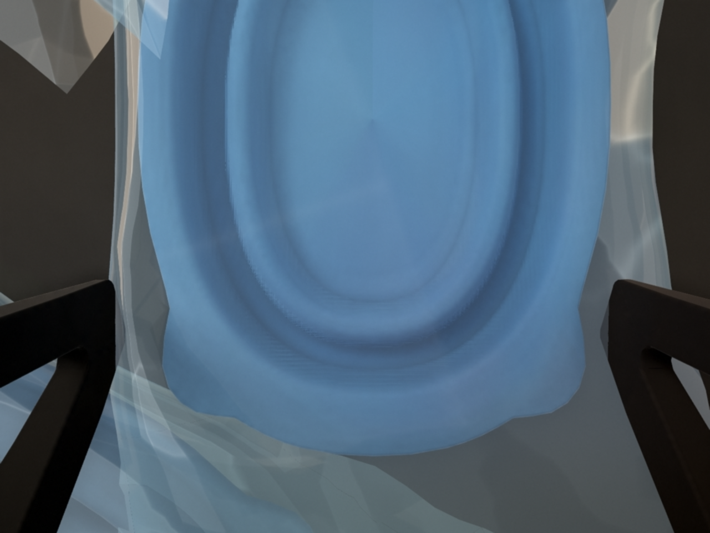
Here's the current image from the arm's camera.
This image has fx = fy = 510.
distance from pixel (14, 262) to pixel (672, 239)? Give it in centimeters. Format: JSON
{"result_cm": 15.4}

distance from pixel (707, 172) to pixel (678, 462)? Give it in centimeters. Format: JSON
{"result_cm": 7.1}

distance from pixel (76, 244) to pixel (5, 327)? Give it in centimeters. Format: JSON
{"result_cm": 5.2}

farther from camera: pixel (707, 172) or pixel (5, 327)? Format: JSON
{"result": "pixel (707, 172)"}

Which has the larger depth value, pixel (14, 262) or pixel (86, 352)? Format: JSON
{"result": "pixel (14, 262)"}

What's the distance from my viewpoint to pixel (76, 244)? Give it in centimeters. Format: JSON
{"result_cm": 11.9}

